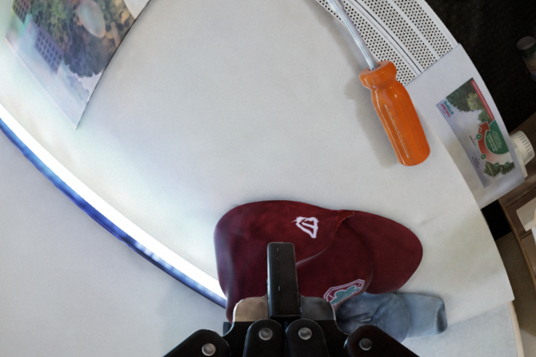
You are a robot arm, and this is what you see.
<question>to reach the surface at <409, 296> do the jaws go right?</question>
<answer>yes</answer>
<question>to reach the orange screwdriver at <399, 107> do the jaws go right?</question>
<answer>yes</answer>
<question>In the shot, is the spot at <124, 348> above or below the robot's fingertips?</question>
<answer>below</answer>
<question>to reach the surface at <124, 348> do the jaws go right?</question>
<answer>no</answer>
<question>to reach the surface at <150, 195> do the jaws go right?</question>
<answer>no</answer>
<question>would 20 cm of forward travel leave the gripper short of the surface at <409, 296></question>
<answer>no</answer>
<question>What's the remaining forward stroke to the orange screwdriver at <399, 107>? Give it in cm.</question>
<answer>9.0</answer>
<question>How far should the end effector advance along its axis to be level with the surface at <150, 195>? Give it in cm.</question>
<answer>20.5</answer>
